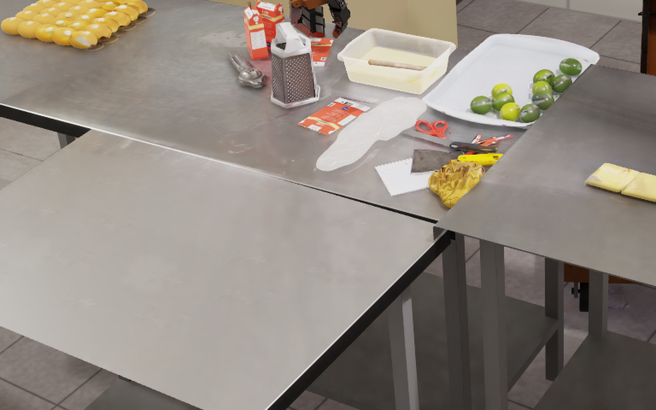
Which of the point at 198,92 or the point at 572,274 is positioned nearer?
the point at 198,92

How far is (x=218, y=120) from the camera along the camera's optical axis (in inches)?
136.00

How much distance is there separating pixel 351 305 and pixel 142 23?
1559mm

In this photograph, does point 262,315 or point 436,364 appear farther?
point 436,364

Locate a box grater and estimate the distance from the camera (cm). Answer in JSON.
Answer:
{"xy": [301, 77], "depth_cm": 345.0}

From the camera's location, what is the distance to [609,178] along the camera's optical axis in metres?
2.936

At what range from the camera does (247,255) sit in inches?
115.50

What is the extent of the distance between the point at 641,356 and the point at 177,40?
5.089ft

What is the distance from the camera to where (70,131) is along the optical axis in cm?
353.0

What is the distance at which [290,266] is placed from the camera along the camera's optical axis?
288.4 centimetres

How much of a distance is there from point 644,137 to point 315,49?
1.011 m

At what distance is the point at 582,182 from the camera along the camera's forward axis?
2.980m

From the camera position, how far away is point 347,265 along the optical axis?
287.0 cm

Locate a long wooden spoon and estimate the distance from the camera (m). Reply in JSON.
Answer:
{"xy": [396, 65], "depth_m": 3.295}

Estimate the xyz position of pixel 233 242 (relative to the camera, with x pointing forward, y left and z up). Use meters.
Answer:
(2.983, 0.206, -0.081)

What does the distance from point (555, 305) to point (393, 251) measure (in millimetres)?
1020

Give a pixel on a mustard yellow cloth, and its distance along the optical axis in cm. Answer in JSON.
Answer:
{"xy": [452, 189], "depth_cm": 302.0}

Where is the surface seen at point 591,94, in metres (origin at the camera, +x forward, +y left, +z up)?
(3.308, -0.639, 0.268)

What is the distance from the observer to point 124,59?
3.801 m
